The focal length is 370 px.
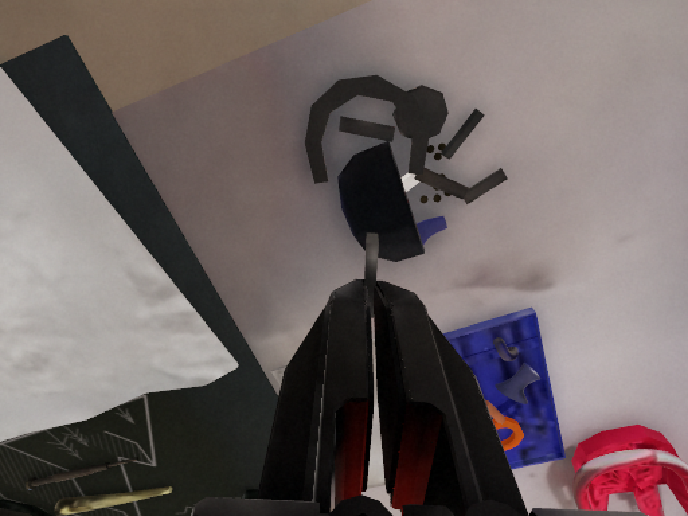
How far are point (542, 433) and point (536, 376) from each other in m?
0.067

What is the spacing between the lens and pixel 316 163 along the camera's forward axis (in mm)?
157

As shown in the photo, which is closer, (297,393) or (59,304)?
(297,393)

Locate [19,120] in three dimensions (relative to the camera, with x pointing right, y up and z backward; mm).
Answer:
(-137, 58, -155)

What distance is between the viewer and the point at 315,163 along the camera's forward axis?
6.18 inches

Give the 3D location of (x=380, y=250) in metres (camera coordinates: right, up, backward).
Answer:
(0.017, 0.003, -0.167)

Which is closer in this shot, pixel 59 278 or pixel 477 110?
pixel 477 110

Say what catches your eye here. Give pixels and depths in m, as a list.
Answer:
- blue-purple curved block [425, 233]: 0.168 m
- dark grey bar [364, 129]: 0.153 m
- blue-grey flared block [518, 391]: 0.205 m
- dark grey cover [433, 98]: 0.146 m
- red curved shell [608, 465]: 0.213 m

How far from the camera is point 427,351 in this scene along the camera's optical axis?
0.064 metres

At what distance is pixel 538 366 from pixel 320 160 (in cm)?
17.1

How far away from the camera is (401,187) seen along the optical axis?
0.155 metres

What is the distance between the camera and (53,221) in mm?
176

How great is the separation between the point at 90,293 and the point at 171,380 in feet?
0.230

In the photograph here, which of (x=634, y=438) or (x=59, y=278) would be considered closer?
(x=59, y=278)

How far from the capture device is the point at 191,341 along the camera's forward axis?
0.690ft

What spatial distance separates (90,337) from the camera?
0.688 feet

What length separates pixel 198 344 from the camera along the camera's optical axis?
0.211 metres

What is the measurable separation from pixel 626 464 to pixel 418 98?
0.763 ft
